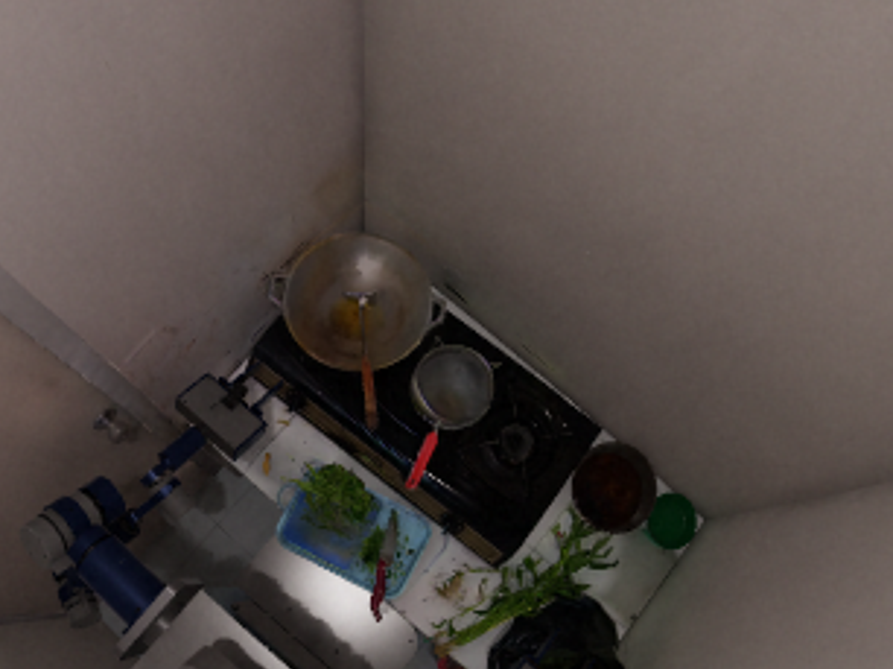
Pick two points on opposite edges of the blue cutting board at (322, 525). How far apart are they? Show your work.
Real size ≈ 16.3 cm
Edges: (292, 511), (361, 543)
Size in the image = √((361 − 292)² + (543 − 511)²) = 76 px
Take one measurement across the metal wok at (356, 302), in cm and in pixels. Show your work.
Real size ≈ 29.4 cm
Edges: (298, 341), (417, 262)
Size in the image = √((417 − 298)² + (341 − 262)²) = 143 px
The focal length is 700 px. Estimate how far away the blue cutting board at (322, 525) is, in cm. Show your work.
Distance = focal length × real size / size in the image = 700 × 16.3 / 76 = 150.1 cm
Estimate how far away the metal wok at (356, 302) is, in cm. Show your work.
Distance = focal length × real size / size in the image = 700 × 29.4 / 143 = 143.9 cm
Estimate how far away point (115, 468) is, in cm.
159.9
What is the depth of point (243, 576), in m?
1.905
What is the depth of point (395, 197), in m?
1.363
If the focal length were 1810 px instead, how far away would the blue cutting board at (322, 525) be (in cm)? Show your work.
Distance = focal length × real size / size in the image = 1810 × 16.3 / 76 = 388.2 cm
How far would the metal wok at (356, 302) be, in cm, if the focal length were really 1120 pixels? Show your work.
Distance = focal length × real size / size in the image = 1120 × 29.4 / 143 = 230.3 cm
